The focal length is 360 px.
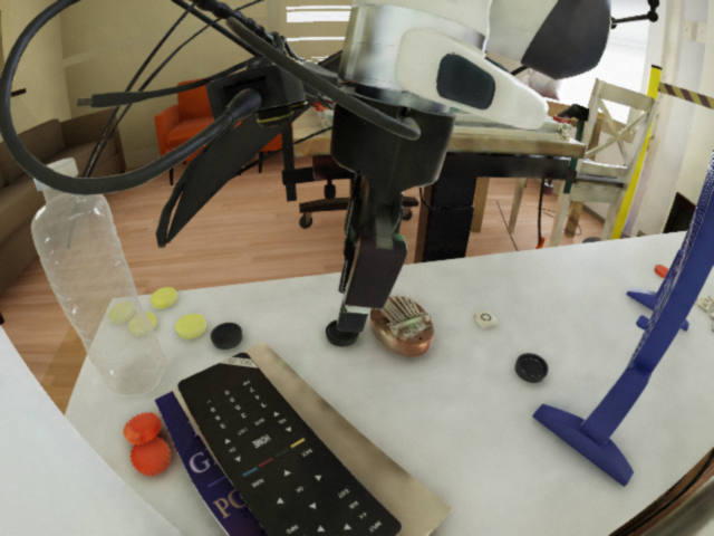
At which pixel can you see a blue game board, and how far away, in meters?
(592, 447), 0.205 meters

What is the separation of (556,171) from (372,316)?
589 mm

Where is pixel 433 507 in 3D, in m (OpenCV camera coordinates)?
(0.044, 0.137, 0.172)

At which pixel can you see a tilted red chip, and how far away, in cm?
(152, 427), 22.2 cm

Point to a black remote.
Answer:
(292, 471)

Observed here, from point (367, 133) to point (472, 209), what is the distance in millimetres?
559

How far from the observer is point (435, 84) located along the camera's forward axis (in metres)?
0.163

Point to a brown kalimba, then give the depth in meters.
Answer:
(393, 324), 0.307 meters

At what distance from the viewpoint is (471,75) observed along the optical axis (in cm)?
15.0

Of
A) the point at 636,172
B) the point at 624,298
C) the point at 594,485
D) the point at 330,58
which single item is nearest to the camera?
the point at 594,485

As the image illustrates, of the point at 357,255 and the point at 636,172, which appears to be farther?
the point at 636,172

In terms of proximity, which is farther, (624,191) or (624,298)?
(624,191)

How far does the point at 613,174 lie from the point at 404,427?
1.545m

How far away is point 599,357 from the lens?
0.298m

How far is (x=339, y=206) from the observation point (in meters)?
1.801

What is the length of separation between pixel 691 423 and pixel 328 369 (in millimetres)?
355

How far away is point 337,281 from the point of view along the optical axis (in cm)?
40.7

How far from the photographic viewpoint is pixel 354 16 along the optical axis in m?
0.174

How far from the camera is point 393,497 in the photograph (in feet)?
0.586

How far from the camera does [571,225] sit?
1.788m

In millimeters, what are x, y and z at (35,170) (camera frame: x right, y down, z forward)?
(-88, -27, 69)

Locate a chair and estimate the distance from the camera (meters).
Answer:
(610, 191), 1.318 meters

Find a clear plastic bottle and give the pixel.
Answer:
[64,233]
